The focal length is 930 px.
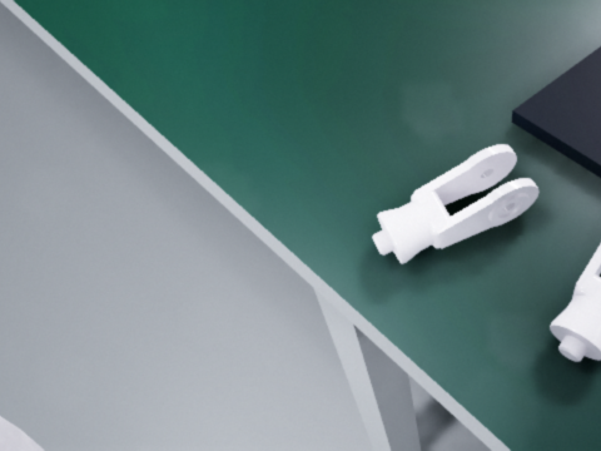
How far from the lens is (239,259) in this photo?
50.82 inches

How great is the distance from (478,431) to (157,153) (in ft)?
3.38

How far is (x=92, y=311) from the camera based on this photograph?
1.29 m

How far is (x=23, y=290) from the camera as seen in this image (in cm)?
132.2

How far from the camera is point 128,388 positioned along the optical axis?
1.23 metres

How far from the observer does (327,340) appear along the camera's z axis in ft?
4.00

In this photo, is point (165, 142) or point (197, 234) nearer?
point (165, 142)

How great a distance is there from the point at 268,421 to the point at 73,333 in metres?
0.31

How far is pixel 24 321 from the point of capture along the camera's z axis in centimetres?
130.0

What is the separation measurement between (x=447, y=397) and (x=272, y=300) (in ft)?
2.75

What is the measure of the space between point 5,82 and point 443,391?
4.063 ft

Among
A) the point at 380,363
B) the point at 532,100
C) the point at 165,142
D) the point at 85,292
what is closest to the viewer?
the point at 532,100

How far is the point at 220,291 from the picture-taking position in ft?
4.18

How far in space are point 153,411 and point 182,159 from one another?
76.9 cm

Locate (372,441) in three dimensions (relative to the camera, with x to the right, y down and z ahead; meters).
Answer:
(0.083, 0.249, 1.070)

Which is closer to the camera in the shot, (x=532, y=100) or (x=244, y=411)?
(x=532, y=100)

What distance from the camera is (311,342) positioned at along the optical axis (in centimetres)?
122.2

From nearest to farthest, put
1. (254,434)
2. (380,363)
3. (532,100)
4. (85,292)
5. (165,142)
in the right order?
(532,100), (165,142), (380,363), (254,434), (85,292)

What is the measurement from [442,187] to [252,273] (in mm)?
857

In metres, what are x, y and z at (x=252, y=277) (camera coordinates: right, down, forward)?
(-0.066, 0.071, 1.276)

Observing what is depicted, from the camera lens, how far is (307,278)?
0.48 meters

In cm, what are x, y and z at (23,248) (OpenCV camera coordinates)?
(-40.3, 3.4, 135.2)

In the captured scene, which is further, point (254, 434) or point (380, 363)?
point (254, 434)
